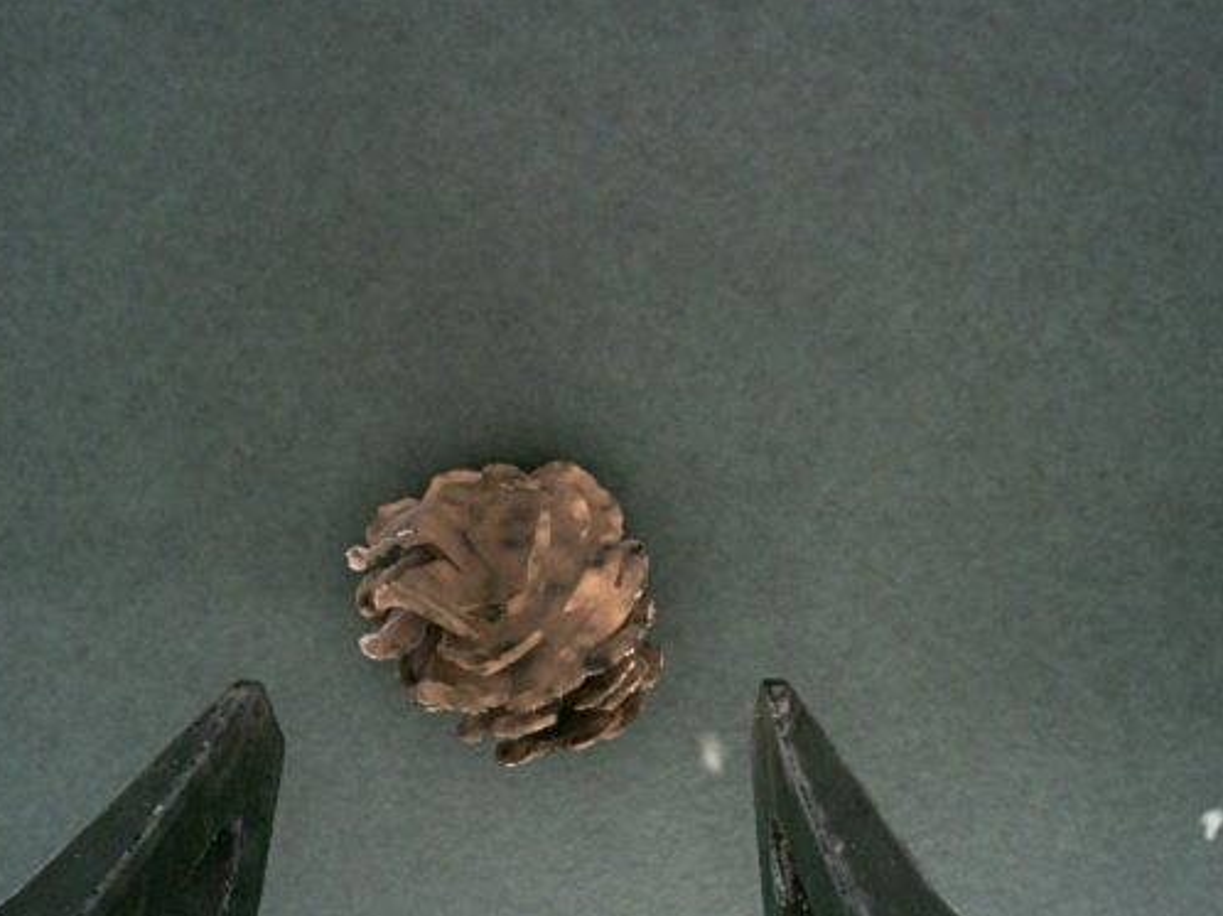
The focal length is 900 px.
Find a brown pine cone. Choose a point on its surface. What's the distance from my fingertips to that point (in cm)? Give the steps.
Where the fingertips would meet: pixel (515, 710), depth ≈ 11.1 cm
Brown pine cone: pixel (512, 627), depth ≈ 12.1 cm
Forward = object depth - fingertip depth = 12.1 - 11.1 = 1.0 cm
Right of the fingertips ≈ -0.1 cm
Down from the fingertips ≈ -0.8 cm
Distance = √(forward² + right² + down²) = √(1.0² + (-0.1)² + (-0.8)²) = 1.3 cm
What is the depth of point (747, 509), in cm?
15.0
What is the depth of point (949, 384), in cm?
14.9
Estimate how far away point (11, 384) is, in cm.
14.8
